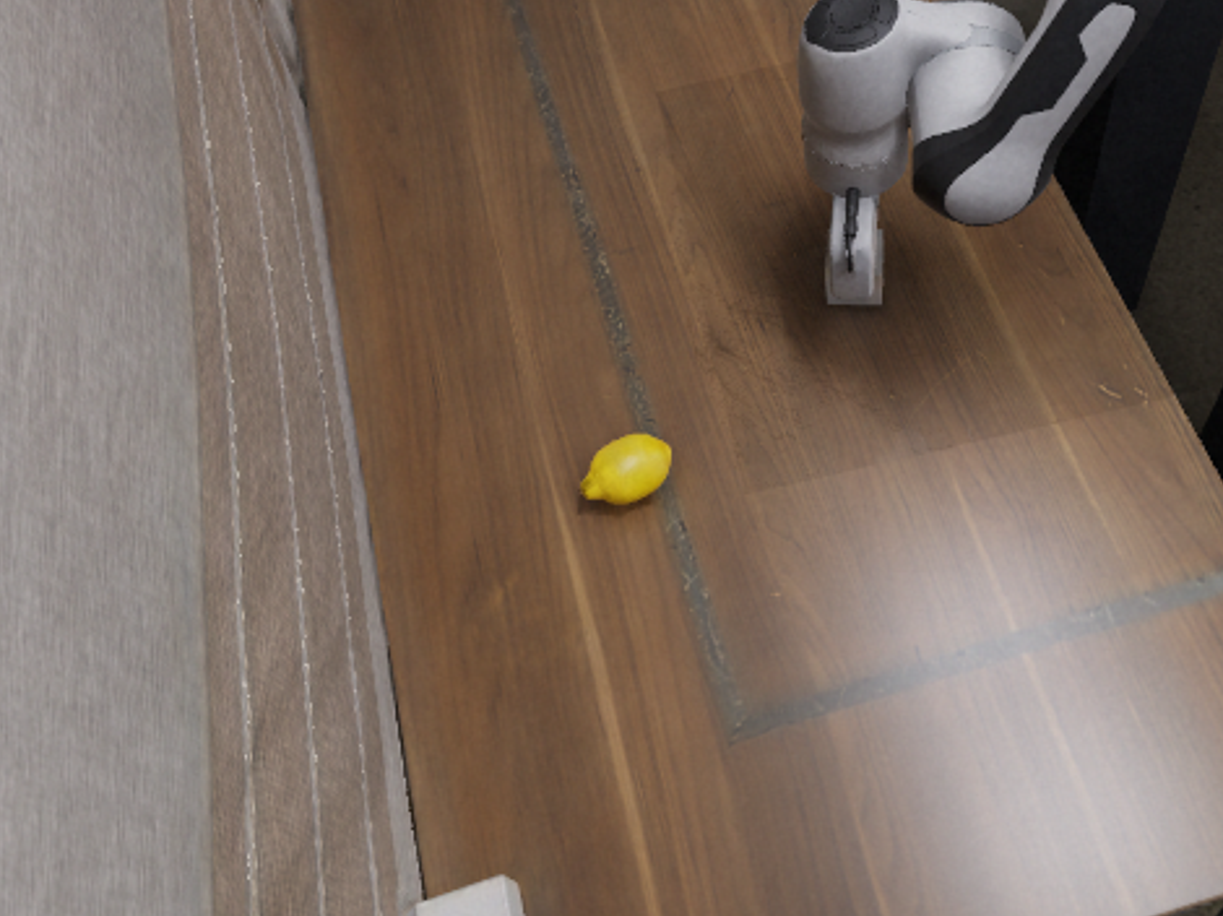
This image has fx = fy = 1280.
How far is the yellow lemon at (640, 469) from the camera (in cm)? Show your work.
True span ≈ 6.9 cm
Edge pixels: (591, 469), (668, 469)
Apparent span = 668 - 591 = 77 px
Distance = focal length × true span / apparent span = 1280 × 6.9 / 77 = 114.7 cm
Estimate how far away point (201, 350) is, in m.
0.877
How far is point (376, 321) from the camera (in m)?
1.307
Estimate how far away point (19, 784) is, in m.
0.517
